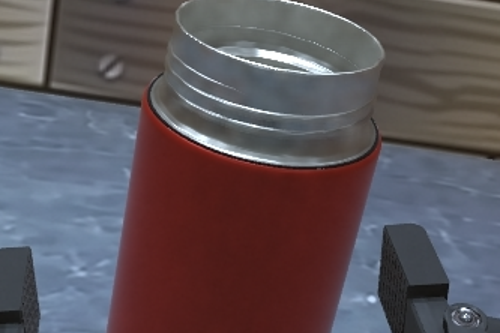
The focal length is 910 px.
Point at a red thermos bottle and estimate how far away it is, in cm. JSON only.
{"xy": [209, 218], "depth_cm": 22.4}
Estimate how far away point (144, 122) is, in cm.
23.7
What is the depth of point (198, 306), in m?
0.23
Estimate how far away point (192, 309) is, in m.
0.23
